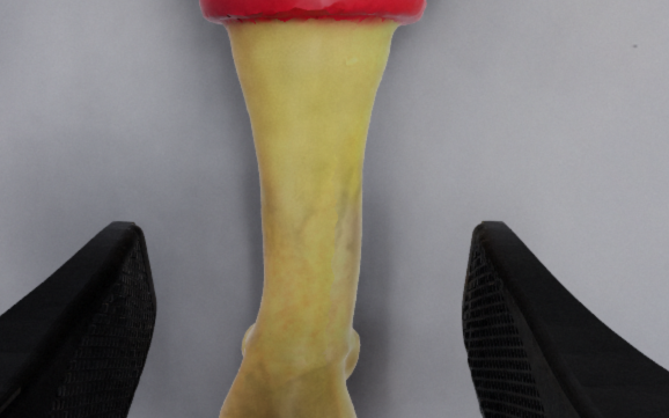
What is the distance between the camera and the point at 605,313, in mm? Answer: 185mm.
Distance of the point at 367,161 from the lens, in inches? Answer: It's about 8.0in away.
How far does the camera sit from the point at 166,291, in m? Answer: Close to 0.239m.
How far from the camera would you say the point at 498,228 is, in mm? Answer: 120mm or so.
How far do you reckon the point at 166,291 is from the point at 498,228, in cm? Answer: I'd say 14.8cm.
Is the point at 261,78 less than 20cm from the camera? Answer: yes
